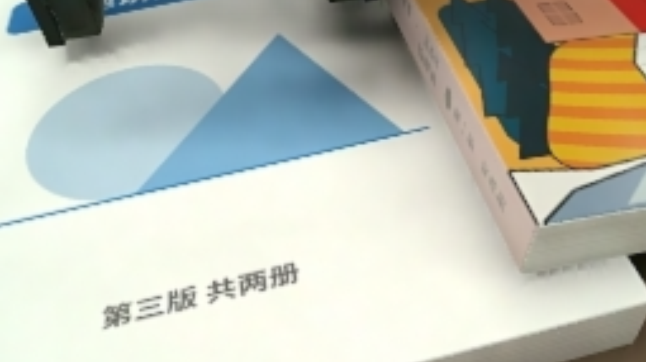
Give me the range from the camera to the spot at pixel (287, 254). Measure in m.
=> Its depth is about 0.133m.
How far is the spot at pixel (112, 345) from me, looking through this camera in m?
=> Looks like 0.124m.
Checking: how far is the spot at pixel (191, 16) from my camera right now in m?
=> Around 0.201m.
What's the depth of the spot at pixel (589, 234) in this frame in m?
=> Approximately 0.112m.
